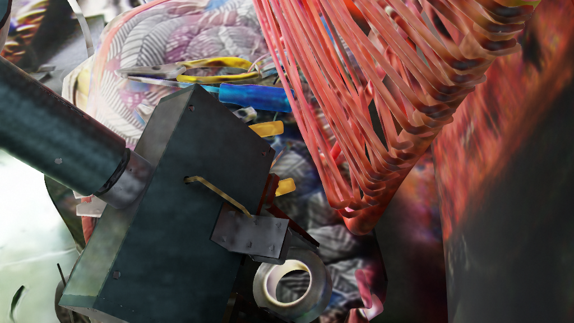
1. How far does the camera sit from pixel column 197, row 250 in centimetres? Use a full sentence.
Relative to the camera, pixel column 197, row 250 sits at a depth of 28.7 centimetres.
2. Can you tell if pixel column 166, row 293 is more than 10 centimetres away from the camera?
yes
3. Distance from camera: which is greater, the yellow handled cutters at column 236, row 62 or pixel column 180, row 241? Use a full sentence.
Comparing pixel column 180, row 241 and the yellow handled cutters at column 236, row 62, the more distant object is the yellow handled cutters at column 236, row 62.
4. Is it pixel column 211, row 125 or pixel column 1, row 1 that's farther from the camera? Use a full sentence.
Of the pair pixel column 211, row 125 and pixel column 1, row 1, the one farther out is pixel column 211, row 125.
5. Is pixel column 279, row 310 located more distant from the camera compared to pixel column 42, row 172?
yes
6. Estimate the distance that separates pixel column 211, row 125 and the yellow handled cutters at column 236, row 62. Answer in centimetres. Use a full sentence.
The 3D distance between pixel column 211, row 125 and the yellow handled cutters at column 236, row 62 comes to 29.0 centimetres.
